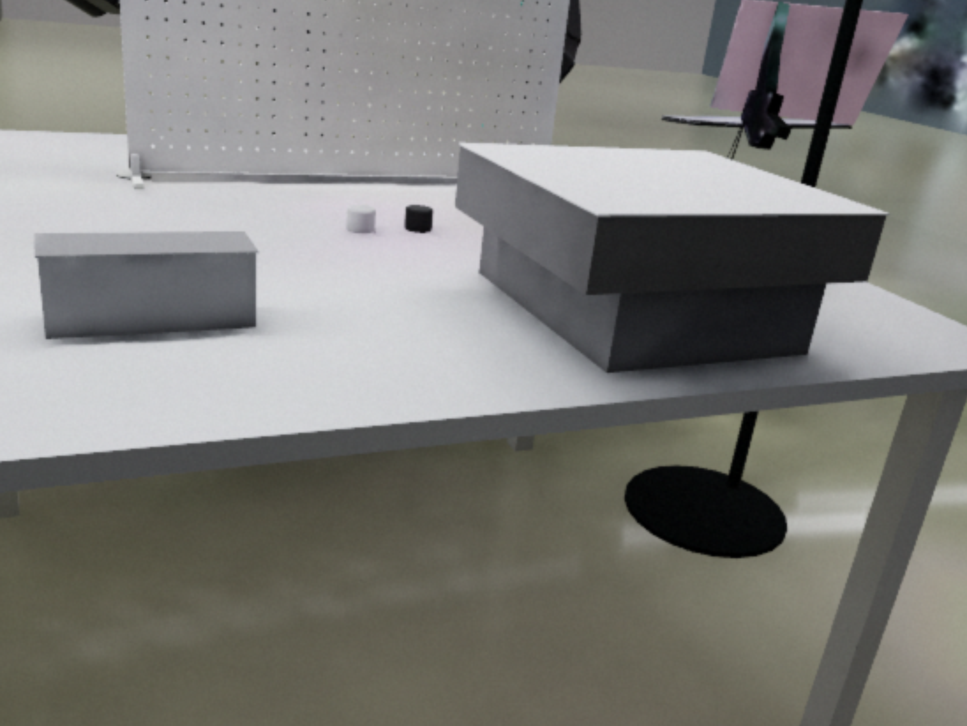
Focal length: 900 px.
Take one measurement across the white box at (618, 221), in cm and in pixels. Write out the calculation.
Real span ≈ 43.3 cm
Edges: (467, 216), (882, 230)
Span in pixels = sqrt((882 - 467)^2 + (230 - 216)^2) = 415 px
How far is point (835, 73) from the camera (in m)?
1.81
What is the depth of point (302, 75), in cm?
141.5
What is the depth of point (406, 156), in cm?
154.2
